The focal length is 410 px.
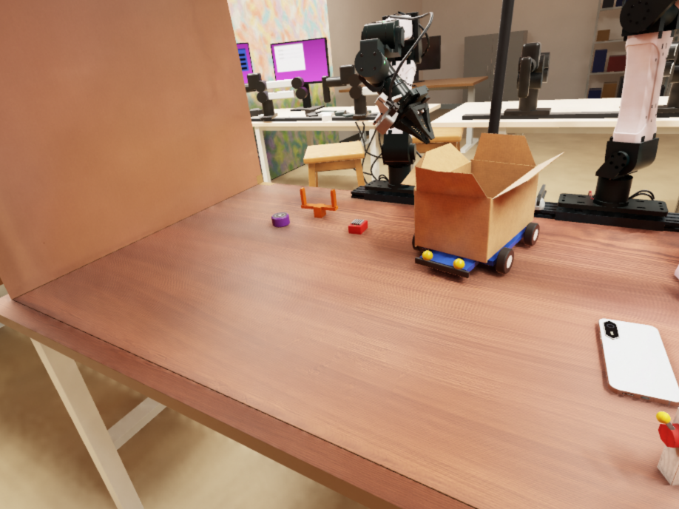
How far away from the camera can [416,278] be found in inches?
29.98

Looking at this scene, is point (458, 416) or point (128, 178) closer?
point (458, 416)

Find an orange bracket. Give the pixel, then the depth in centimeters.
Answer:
[316,209], 107.7 centimeters

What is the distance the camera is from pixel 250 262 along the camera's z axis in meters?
0.89

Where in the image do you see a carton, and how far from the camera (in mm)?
(445,189), 706 mm

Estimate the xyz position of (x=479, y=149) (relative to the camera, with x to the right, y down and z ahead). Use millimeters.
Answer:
(308, -232, 884)

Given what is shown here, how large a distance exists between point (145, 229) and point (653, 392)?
1090 millimetres

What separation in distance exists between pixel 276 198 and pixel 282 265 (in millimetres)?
466

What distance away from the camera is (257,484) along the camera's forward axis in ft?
4.01

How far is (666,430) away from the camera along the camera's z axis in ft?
1.21

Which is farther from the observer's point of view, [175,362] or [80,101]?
[80,101]

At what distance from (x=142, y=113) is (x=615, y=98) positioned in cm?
239.9

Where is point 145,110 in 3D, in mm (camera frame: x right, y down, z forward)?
(-496, -368, 1024)

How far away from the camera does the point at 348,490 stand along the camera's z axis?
16.66 inches

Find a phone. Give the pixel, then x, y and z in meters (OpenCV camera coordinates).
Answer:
(637, 356), at (0.381, 0.130, 0.522)

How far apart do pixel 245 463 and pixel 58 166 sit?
1.00 meters

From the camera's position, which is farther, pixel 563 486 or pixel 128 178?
pixel 128 178

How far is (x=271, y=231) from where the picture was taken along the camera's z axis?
3.387 ft

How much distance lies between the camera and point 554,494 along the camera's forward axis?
15.28 inches

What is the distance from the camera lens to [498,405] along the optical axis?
1.591ft
